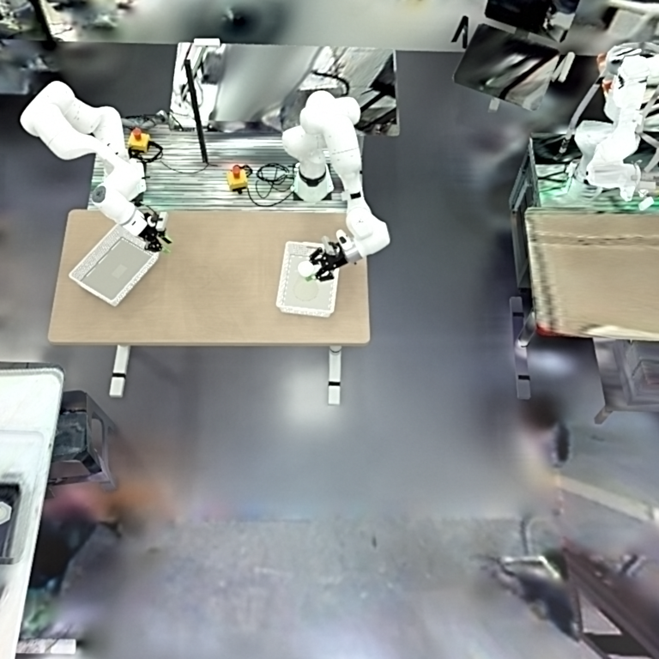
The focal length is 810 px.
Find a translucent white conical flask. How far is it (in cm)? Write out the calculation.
Pixel: (309, 293)
Edges: (295, 283), (317, 294)
Size in the image = √((317 - 295)² + (294 - 283)²) = 25 px
Actual size ≈ 9.8 cm
Distance from the camera = focal length × actual size / size in the image = 810 × 9.8 / 25 = 317.5 cm
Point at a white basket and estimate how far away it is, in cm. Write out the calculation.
Pixel: (118, 267)
Edges: (95, 247), (136, 283)
Size in the image = √((136 - 95)² + (283 - 247)²) = 55 px
Actual size ≈ 21.4 cm
Distance from the camera = focal length × actual size / size in the image = 810 × 21.4 / 55 = 315.2 cm
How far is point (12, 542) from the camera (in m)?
2.680
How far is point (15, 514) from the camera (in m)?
2.725
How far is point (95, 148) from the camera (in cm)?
285.0
